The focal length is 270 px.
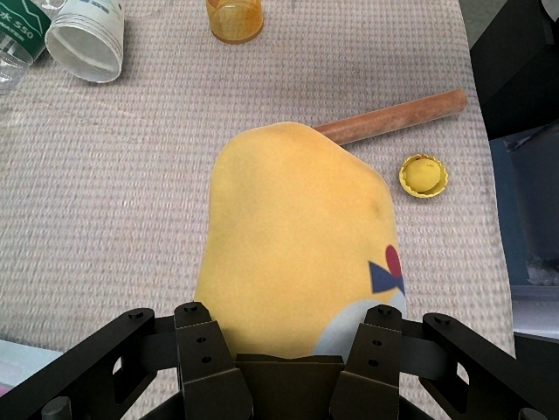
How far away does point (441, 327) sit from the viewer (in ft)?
0.303

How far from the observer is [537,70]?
0.389 m

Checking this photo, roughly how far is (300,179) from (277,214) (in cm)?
2.0

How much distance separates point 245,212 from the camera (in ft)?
0.381

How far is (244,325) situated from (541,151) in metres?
0.508

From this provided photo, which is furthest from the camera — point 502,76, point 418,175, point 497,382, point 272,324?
point 502,76

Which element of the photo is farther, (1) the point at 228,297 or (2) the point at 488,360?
(1) the point at 228,297

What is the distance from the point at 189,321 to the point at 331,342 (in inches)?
1.96

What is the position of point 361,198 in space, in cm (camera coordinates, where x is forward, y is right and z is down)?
(13.0, 3.9, -0.6)

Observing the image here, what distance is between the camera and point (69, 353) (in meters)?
0.078

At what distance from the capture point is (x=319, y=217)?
11.2 centimetres

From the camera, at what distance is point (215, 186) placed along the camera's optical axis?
0.462 feet

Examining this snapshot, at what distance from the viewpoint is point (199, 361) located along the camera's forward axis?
2.66 inches

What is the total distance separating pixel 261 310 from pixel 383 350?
4.0 cm

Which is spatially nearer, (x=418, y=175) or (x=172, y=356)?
(x=172, y=356)

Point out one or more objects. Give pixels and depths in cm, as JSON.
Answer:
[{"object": "brown wooden stick", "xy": [458, 98], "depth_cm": 29.8}, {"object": "small yellow toy bird", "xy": [415, 178], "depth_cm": 27.3}, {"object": "white paper cup", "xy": [95, 11], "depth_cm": 30.3}]

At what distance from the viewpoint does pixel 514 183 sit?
1.439 feet

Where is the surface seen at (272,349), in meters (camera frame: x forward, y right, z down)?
(0.090, -0.002, 0.046)
